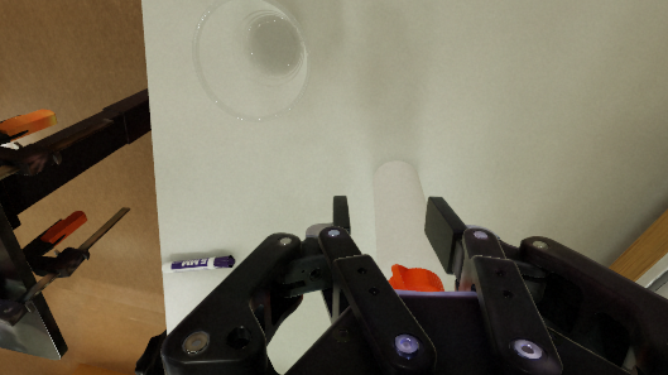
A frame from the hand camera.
Q: Which would the camera see as farther away: the spot at pixel (330,41) or the spot at pixel (661,342)?
A: The spot at pixel (330,41).
Q: Which would the camera see as farther away: the plastic cup at (254,63) or the spot at pixel (442,188)?
A: The spot at pixel (442,188).
Q: Which would the camera see as farther away: the spot at pixel (100,148) or the spot at pixel (63,73)?
A: The spot at pixel (63,73).
Q: Which would the camera see as farther away: the spot at pixel (322,317) or the spot at pixel (336,270)?
A: The spot at pixel (322,317).
